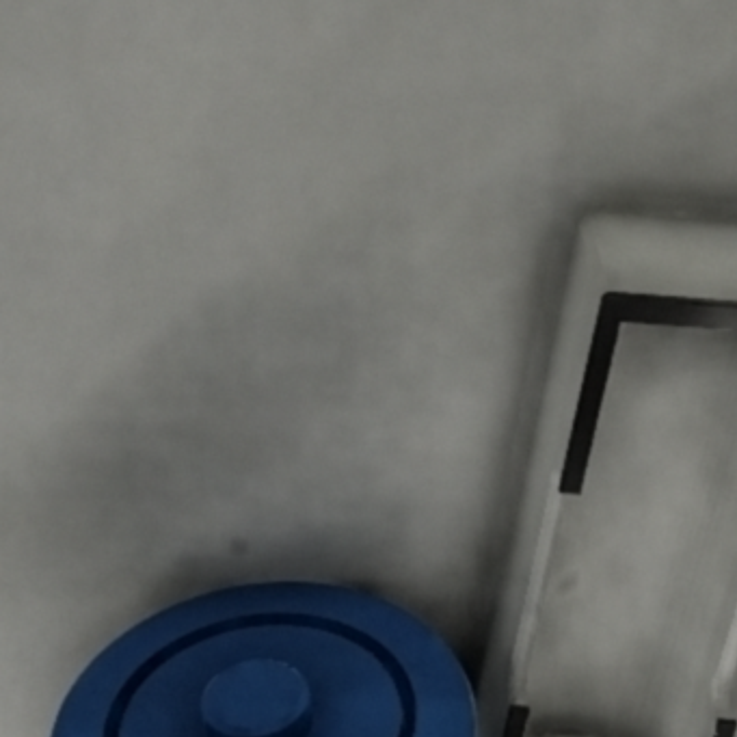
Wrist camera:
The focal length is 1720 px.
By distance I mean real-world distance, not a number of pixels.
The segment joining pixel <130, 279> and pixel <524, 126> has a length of 31 millimetres.
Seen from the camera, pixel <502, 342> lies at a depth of 133 millimetres.
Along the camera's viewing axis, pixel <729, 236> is 125 millimetres out.
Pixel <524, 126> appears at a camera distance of 123 millimetres.
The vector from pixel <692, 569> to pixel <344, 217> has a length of 42 millimetres.
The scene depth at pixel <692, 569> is 142 millimetres.
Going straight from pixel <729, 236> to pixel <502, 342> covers 19 millimetres.
